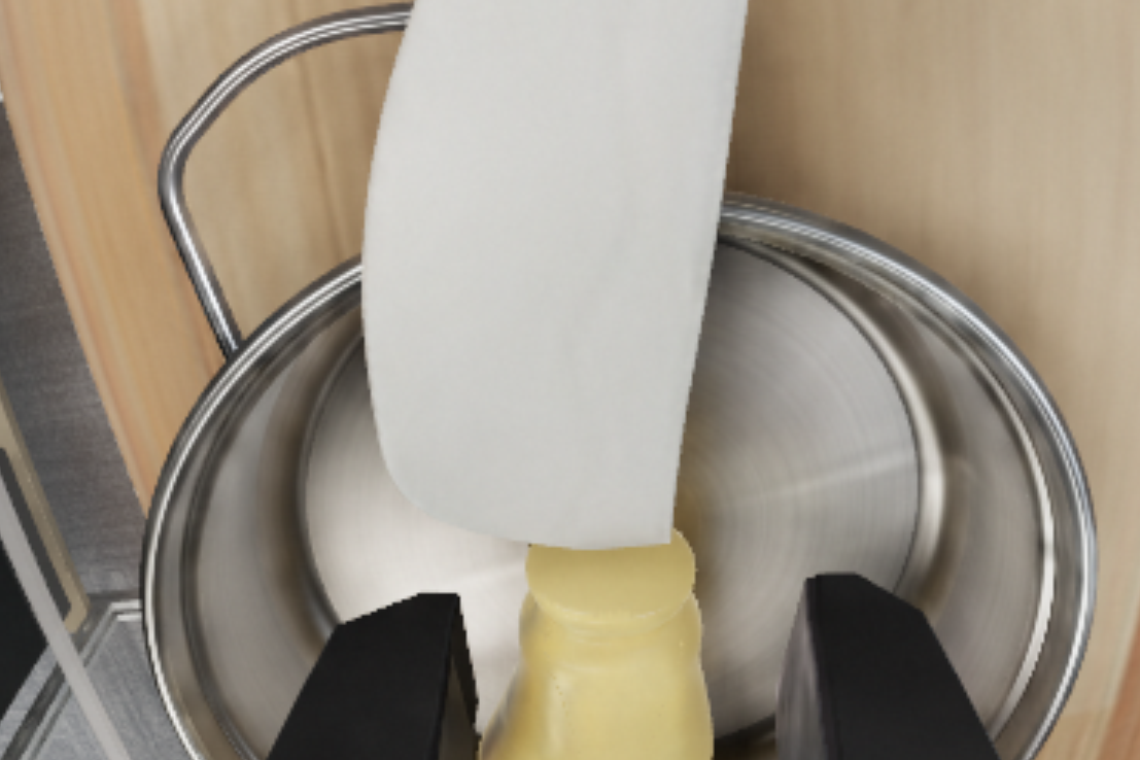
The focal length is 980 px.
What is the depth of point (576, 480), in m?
0.085
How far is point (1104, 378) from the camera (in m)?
0.112
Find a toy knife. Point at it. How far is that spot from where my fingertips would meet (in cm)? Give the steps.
Where the fingertips would meet: pixel (627, 650), depth ~ 10.4 cm
Toy knife: pixel (526, 180), depth ~ 6.4 cm
Ahead = object depth - fingertip depth = 6.4 - 10.4 = -4.0 cm
Right of the fingertips ~ -0.8 cm
Down from the fingertips ~ -3.8 cm
Distance = sqrt(ahead**2 + right**2 + down**2) = sqrt((-4.0)**2 + (-0.8)**2 + (-3.8)**2) = 5.6 cm
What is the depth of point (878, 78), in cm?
9.4
